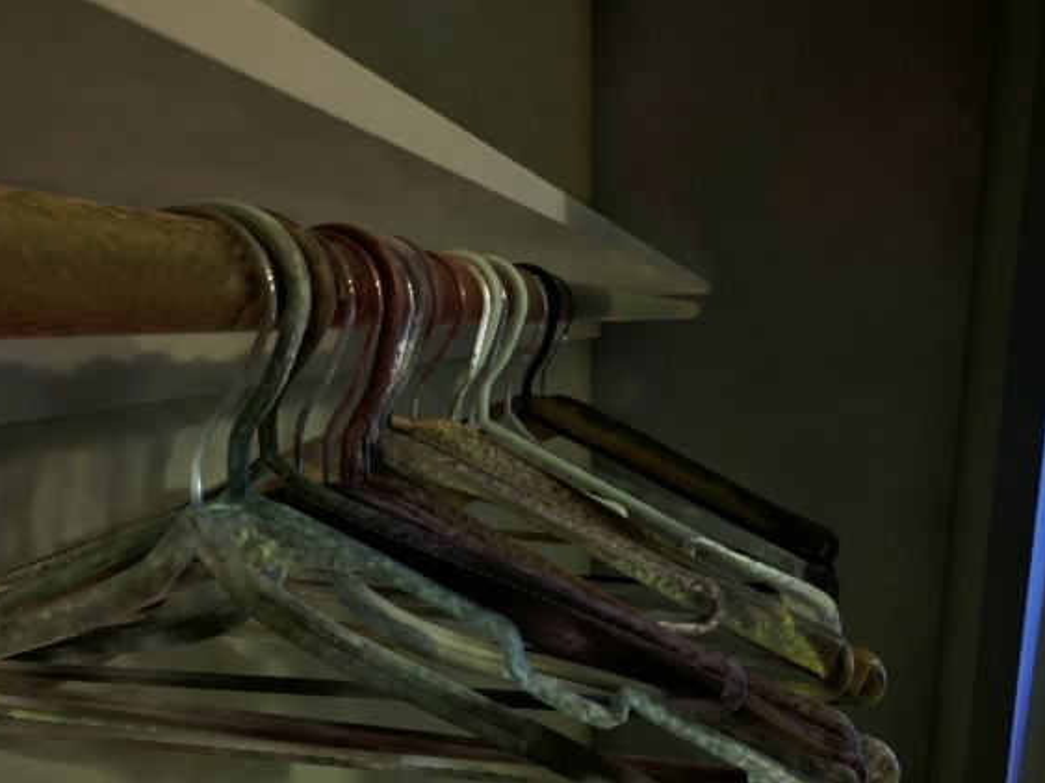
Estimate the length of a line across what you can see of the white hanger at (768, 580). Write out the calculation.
Real span ≈ 8.4 cm
Endpoints: (688, 539), (838, 616)
Span in pixels = √((838 - 688)² + (616 - 539)²) = 169 px
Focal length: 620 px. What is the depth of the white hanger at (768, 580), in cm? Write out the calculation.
Depth = focal length × real span / span in pixels = 620 × 8.4 / 169 = 30.8 cm
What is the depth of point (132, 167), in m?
0.249
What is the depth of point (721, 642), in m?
1.449
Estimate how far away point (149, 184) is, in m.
0.279
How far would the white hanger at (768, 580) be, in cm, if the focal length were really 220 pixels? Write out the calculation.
Depth = focal length × real span / span in pixels = 220 × 8.4 / 169 = 10.9 cm
